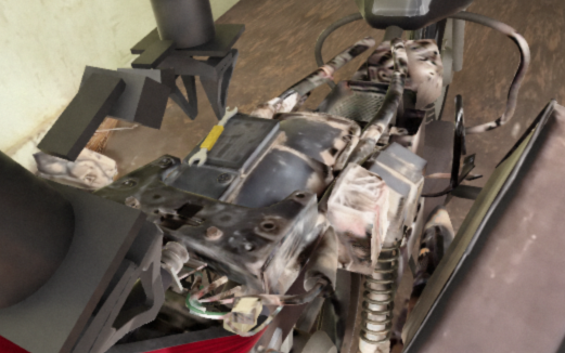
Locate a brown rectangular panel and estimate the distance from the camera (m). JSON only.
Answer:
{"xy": [479, 352], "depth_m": 0.385}

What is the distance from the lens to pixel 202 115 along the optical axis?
1.982 metres

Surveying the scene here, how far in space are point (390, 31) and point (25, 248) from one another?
89.8 cm

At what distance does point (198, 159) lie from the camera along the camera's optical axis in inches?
19.02

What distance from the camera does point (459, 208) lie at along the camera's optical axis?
4.740ft

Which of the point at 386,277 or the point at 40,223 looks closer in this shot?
the point at 40,223

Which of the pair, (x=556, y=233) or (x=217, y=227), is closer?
(x=217, y=227)

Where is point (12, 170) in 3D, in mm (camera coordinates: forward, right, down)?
(157, -104, -2)

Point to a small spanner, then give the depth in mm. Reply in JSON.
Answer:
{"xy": [212, 141], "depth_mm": 496}

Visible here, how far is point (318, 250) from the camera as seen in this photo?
384 mm

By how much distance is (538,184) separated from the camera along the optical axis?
40.7 centimetres

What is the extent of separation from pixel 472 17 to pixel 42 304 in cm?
112.3

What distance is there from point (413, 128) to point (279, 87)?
56.08 inches

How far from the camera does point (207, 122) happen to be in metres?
1.931

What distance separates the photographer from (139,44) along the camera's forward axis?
415mm

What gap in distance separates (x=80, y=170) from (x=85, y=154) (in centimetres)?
7.7

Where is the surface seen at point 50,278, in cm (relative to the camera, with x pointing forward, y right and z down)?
(17.5, -9.7, 4.3)

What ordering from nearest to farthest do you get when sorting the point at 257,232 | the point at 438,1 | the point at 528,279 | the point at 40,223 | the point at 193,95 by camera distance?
the point at 40,223 < the point at 257,232 < the point at 528,279 < the point at 193,95 < the point at 438,1

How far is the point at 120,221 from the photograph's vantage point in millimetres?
182
